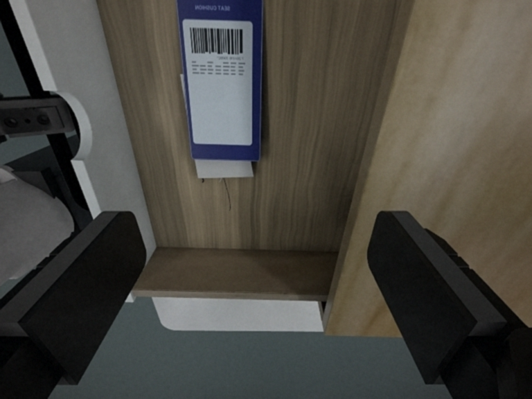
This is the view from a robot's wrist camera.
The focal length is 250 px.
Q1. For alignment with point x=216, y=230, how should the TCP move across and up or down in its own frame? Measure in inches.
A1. 1.9in to the left and 4.3in down

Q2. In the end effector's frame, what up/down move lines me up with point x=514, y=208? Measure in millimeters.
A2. 29mm down

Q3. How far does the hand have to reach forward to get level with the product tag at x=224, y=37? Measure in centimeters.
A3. 13.5cm

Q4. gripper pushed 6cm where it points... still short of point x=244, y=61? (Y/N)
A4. Y

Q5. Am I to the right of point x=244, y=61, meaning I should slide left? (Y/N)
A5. Y

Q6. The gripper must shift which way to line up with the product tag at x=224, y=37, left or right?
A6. left

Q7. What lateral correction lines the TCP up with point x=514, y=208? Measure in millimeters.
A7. 149mm to the right

